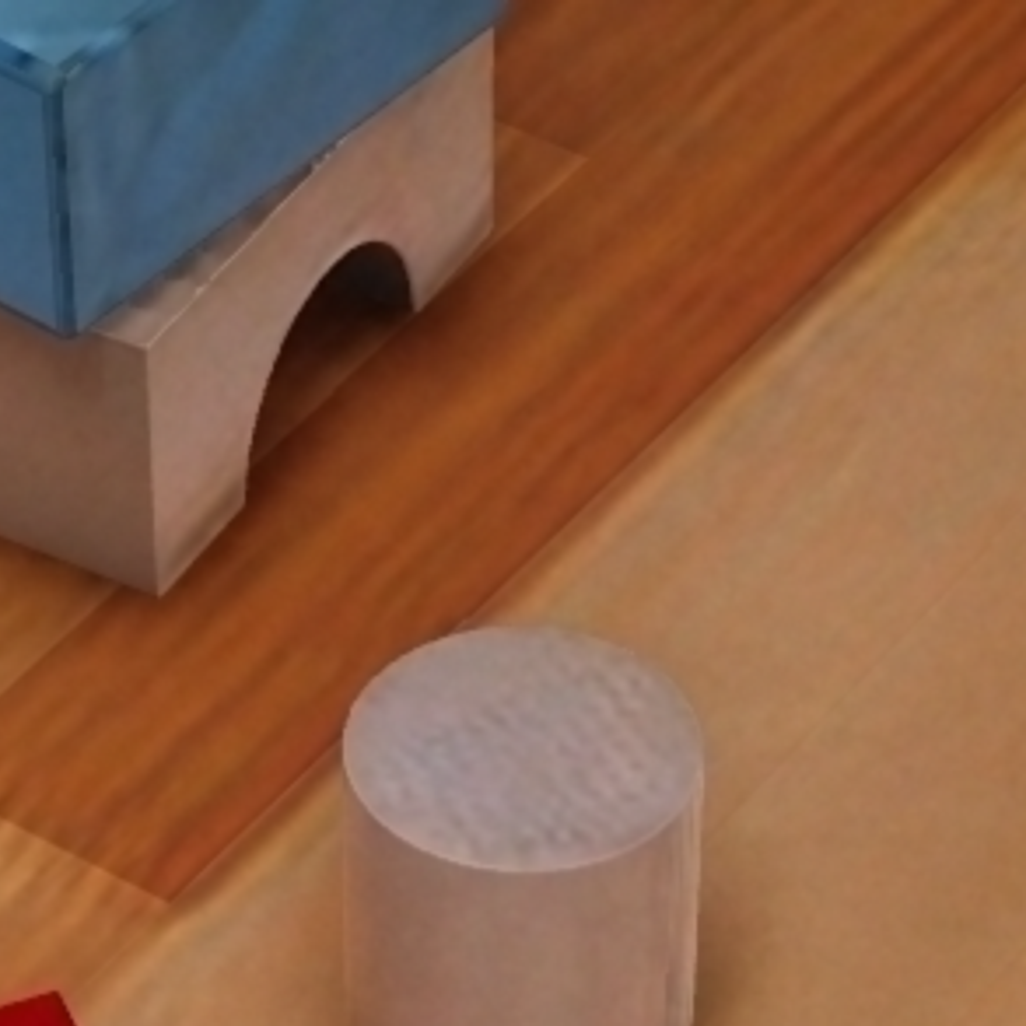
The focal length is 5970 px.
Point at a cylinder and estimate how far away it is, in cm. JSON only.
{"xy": [537, 821], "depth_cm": 46.7}
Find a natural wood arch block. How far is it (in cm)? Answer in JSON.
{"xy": [138, 432], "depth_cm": 51.9}
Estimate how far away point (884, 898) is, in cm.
50.2
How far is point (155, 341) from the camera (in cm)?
51.3
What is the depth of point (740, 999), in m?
0.494
